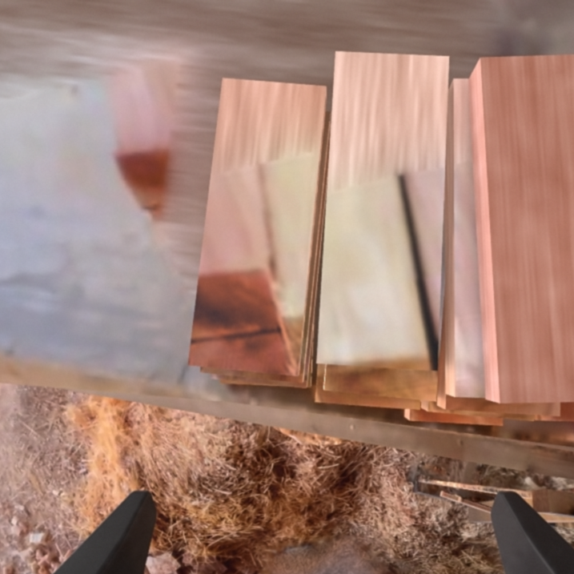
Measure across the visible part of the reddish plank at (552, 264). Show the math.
Actual span ≈ 19.8 cm
Endpoints: (541, 55), (560, 402)
Span in the image = sqrt((560 - 541)^2 + (402 - 55)^2) = 348 px
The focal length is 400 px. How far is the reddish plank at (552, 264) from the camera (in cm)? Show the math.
Depth = focal length * actual span / span in the image = 400 * 19.8 / 348 = 22.8 cm
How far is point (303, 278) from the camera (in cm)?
26.5
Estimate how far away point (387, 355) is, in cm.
24.0
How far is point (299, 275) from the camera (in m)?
0.265
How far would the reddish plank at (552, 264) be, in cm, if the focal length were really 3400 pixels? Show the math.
Depth = focal length * actual span / span in the image = 3400 * 19.8 / 348 = 193.4 cm
